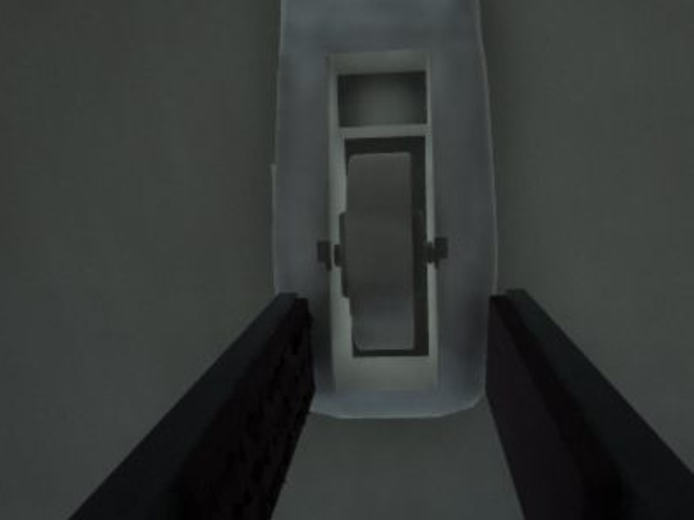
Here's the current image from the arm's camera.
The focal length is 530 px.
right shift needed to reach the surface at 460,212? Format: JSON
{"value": true}
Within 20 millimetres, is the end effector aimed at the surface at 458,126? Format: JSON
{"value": false}
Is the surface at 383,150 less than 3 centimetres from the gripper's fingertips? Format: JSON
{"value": false}
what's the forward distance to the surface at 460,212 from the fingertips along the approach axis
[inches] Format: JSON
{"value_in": 0.7}
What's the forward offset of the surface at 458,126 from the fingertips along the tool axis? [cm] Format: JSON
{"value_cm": 2.6}
